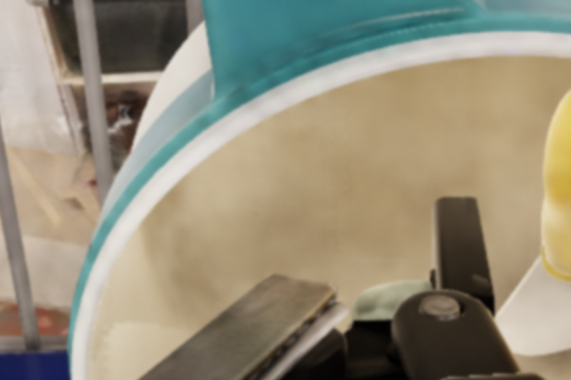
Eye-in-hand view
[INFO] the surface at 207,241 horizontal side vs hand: left
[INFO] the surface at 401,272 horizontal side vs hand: left
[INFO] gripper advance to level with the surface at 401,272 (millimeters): 39
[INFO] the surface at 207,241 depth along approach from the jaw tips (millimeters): 34
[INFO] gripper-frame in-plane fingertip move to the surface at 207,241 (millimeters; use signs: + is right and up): -68, -14
